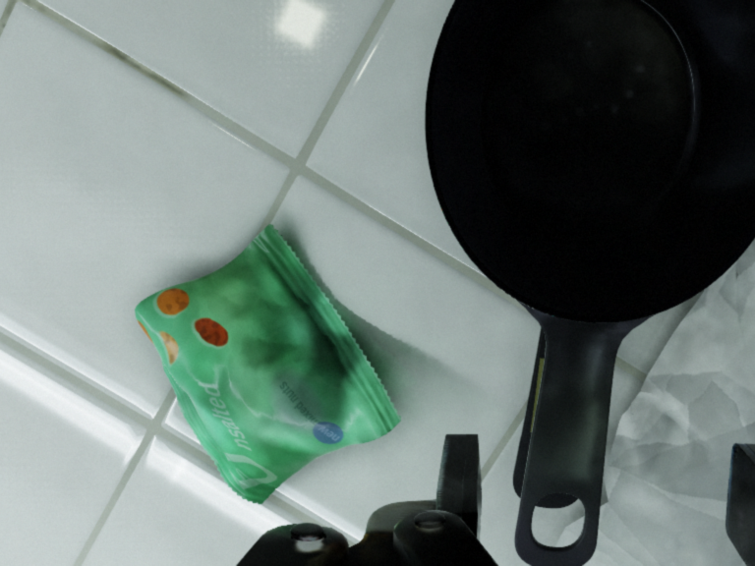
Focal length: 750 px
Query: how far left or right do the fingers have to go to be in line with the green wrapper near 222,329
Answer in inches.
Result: left by 4.4 in
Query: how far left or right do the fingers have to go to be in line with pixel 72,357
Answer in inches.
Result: left by 6.8 in
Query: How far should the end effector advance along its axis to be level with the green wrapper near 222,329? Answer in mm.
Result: 83 mm
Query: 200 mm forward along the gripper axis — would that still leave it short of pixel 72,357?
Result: no
